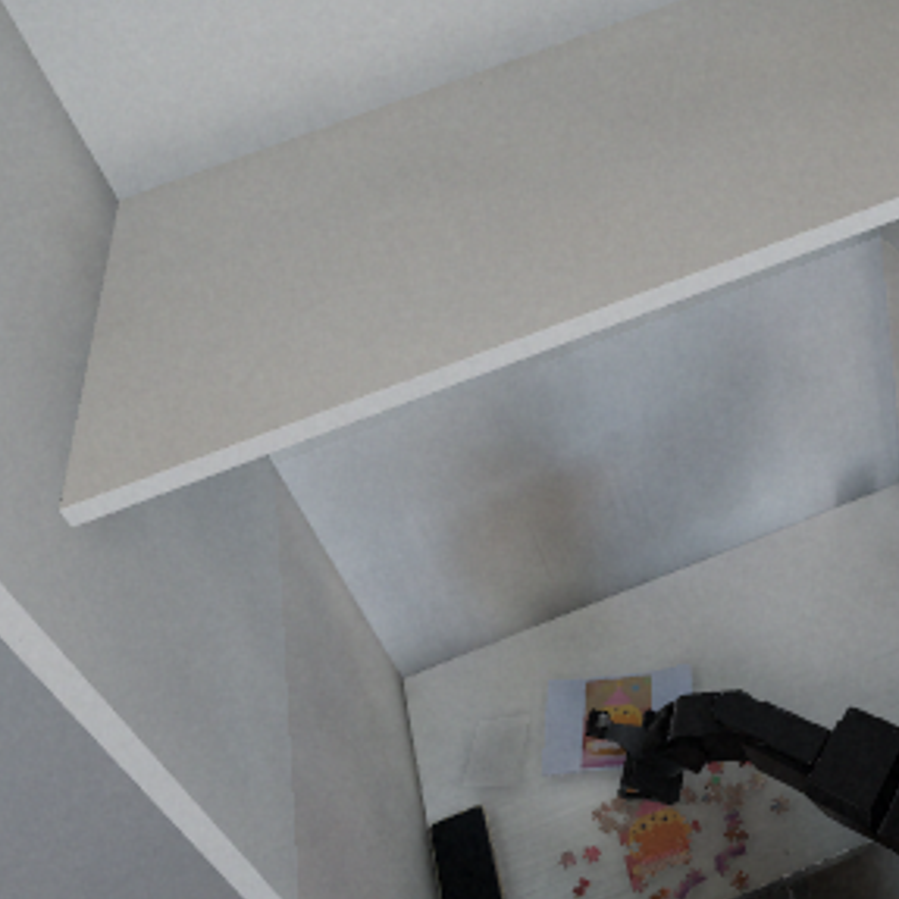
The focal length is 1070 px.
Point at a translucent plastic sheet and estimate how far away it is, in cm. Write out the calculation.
Location: (505, 759)
Edges: (490, 786), (501, 717)
Size in pixels = sqrt((501 - 490)**2 + (786 - 717)**2) = 70 px
Real size ~ 10.1 cm
Distance from the camera = focal length * real size / size in pixels = 1070 * 10.1 / 70 = 154.4 cm
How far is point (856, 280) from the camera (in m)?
1.443
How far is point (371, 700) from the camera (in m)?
1.383
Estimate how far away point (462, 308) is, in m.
0.789
